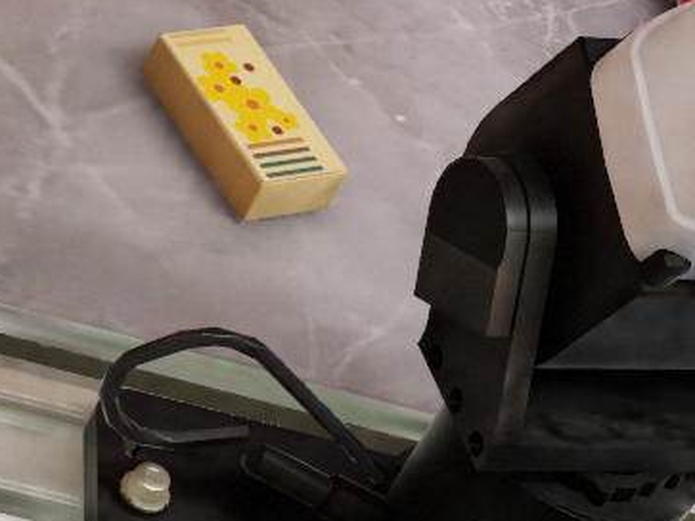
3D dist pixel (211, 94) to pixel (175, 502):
6 inches
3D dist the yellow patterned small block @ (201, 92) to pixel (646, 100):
8 inches
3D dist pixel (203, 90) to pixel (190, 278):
2 inches
